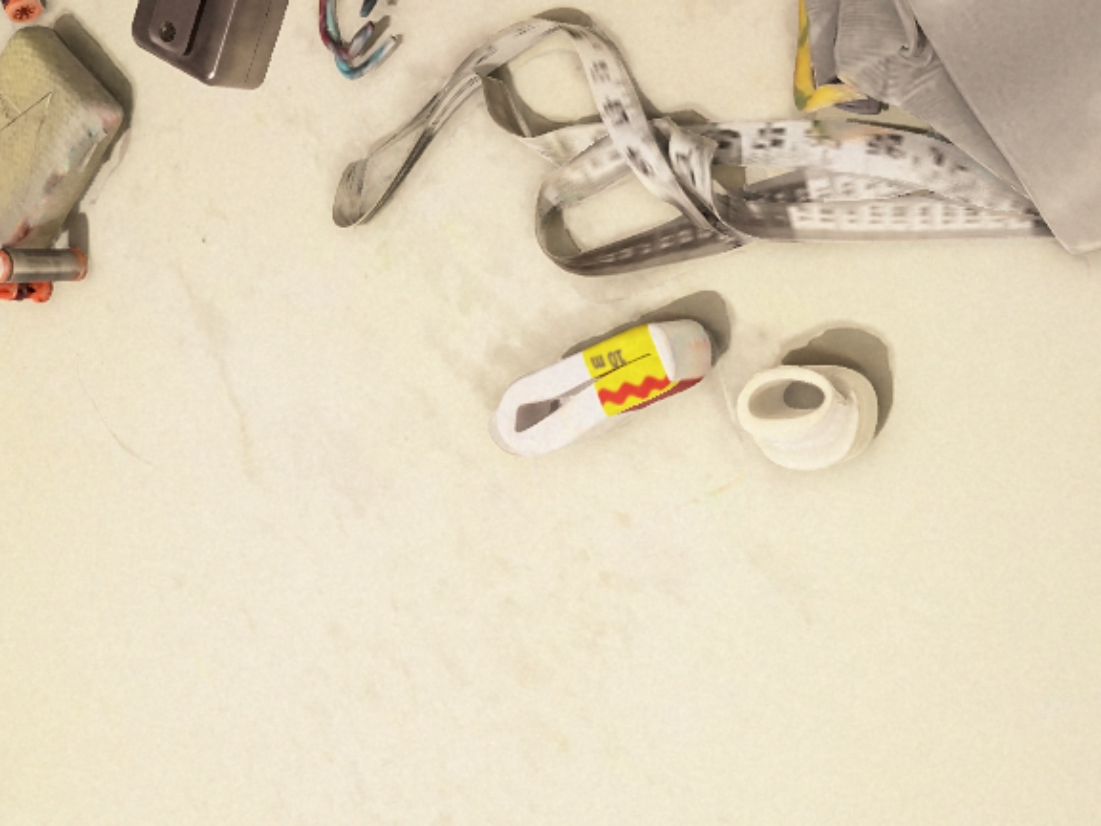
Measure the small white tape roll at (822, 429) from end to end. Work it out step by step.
Actual size: about 6.1 cm
Endpoints: (737, 417), (877, 417)
Apparent size = 877 - 737 = 140 px
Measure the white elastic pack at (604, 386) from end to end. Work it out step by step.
Actual size: about 11.0 cm
Endpoints: (491, 437), (708, 341)
Apparent size = sqrt((708 - 491)^2 + (437 - 341)^2) = 237 px
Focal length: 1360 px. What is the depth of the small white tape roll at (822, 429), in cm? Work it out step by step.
Depth = focal length * actual size / apparent size = 1360 * 6.1 / 140 = 59.3 cm
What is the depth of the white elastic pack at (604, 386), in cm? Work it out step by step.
Depth = focal length * actual size / apparent size = 1360 * 11.0 / 237 = 63.1 cm
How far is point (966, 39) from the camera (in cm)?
53.0
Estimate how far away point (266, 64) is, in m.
0.457
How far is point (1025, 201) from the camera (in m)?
0.538
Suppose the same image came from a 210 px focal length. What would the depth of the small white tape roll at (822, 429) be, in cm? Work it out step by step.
Depth = focal length * actual size / apparent size = 210 * 6.1 / 140 = 9.2 cm
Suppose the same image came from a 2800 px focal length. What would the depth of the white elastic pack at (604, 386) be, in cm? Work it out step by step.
Depth = focal length * actual size / apparent size = 2800 * 11.0 / 237 = 130.0 cm
